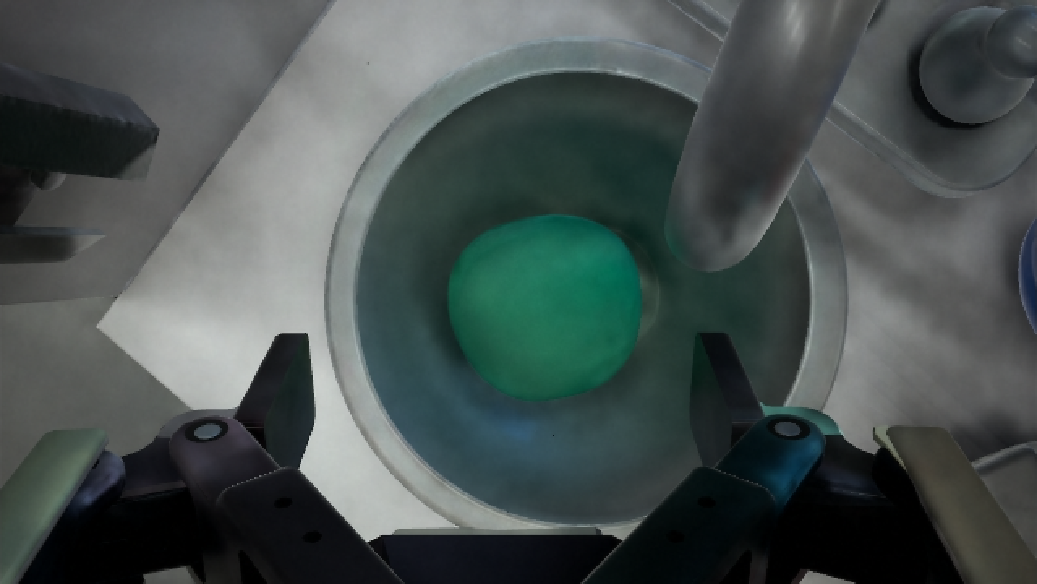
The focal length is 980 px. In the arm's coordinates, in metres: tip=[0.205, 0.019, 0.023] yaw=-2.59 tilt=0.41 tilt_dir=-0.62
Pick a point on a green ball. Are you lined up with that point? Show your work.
Green ball: at (553, 309)
Going straight down, the gripper lands at: (561, 321)
Gap right in the picture ≈ -0.002 m
Gap up in the picture ≈ 0.004 m
Picture right, in the arm's axes = (cos(yaw), sin(yaw)) = (cos(-2.59), sin(-2.59)) = (-0.852, -0.524)
Picture up, in the arm's axes = (-sin(yaw), cos(yaw)) = (0.524, -0.852)
Move = gap right × picture right + gap up × picture up = -0.002 × (-0.852, -0.524) + 0.004 × (0.524, -0.852) = (0.004, -0.002) m
Goal = tip + move = (0.205, 0.019) + (0.004, -0.002) = (0.209, 0.017) m
Distance to move = √(0.004² + (-0.002)²) = 0.004 m
Lined up (within 0.02 m)? 0.004 < 0.02, so yes
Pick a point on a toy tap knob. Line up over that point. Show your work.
Toy tap knob: at (987, 44)
Going straight down, the gripper lands at: (561, 321)
Gap right in the picture ≈ 0.108 m
Gap up in the picture ≈ 0.071 m
Picture right, in the arm's axes = (cos(yaw), sin(yaw)) = (cos(-2.59), sin(-2.59)) = (-0.852, -0.524)
Picture up, in the arm's axes = (-sin(yaw), cos(yaw)) = (0.524, -0.852)
Move = gap right × picture right + gap up × picture up = 0.108 × (-0.852, -0.524) + 0.071 × (0.524, -0.852) = (-0.055, -0.117) m
Goal = tip + move = (0.205, 0.019) + (-0.055, -0.117) = (0.150, -0.098) m
Distance to move = √((-0.055)² + (-0.117)²) = 0.129 m
Lined up to begin with (within 0.02 m)? 0.129 ≥ 0.02, so no
